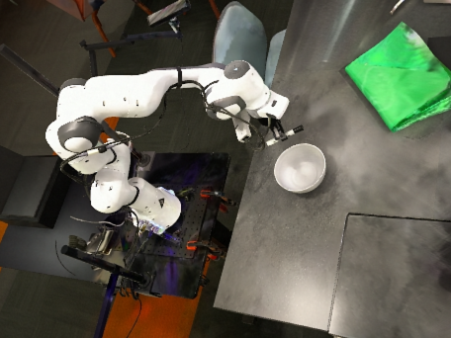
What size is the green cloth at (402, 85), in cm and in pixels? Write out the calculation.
True size: about 24.6 cm
Endpoints: (375, 108), (436, 58)
Apparent size = sqrt((436 - 375)^2 + (108 - 58)^2) = 79 px
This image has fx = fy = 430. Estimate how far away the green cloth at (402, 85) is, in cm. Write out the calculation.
Distance = focal length * true size / apparent size = 430 * 24.6 / 79 = 133.9 cm
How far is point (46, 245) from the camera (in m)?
2.014
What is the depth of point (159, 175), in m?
1.898
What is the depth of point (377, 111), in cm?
143.0
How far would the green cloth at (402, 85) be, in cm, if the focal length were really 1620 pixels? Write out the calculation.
Distance = focal length * true size / apparent size = 1620 * 24.6 / 79 = 504.5 cm
